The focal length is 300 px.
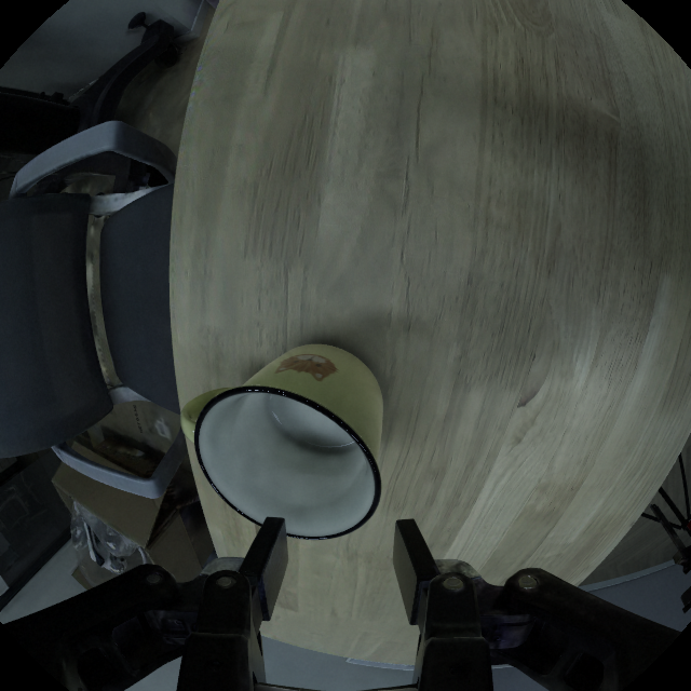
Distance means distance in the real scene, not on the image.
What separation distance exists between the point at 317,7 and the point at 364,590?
0.57 m

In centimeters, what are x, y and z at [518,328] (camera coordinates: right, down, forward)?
(11.0, -1.1, 17.2)

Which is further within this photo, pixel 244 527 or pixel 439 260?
pixel 244 527

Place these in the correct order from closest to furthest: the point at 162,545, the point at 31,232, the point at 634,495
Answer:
the point at 634,495, the point at 31,232, the point at 162,545

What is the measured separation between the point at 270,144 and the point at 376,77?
3.26 inches

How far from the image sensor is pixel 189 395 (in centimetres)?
24.0

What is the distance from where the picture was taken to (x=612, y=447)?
180 mm

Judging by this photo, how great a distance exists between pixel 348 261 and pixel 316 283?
24 millimetres

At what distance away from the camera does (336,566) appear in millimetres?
279

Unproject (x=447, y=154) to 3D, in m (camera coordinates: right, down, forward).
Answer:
(0.061, -0.113, 0.150)

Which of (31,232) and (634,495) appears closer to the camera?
(634,495)

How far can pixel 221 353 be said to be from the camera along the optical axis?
219mm

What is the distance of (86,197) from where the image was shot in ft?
1.36

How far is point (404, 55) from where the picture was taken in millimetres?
131

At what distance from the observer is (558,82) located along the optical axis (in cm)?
11.3

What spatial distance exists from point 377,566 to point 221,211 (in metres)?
0.36

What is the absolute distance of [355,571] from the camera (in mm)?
277

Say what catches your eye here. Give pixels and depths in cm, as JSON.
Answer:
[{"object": "mug", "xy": [253, 433], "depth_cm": 18.6}]
